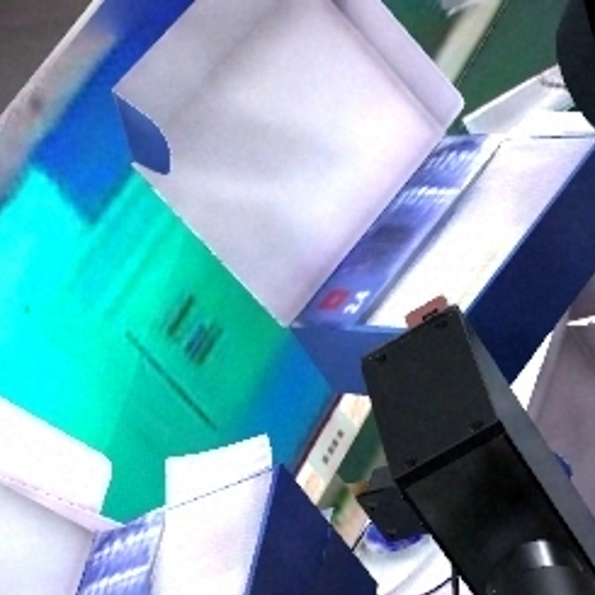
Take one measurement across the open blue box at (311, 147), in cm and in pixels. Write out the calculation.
Physical size ≈ 14.8 cm
Edges: (184, 10), (414, 258)
Apparent size = sqrt((414 - 184)^2 + (258 - 10)^2) = 338 px
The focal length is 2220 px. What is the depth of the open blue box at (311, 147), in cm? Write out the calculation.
Distance = focal length * physical size / apparent size = 2220 * 14.8 / 338 = 97.2 cm
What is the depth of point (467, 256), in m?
0.972
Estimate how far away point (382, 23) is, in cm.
101.8
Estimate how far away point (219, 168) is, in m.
0.987
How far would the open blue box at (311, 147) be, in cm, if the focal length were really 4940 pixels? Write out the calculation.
Distance = focal length * physical size / apparent size = 4940 * 14.8 / 338 = 216.3 cm
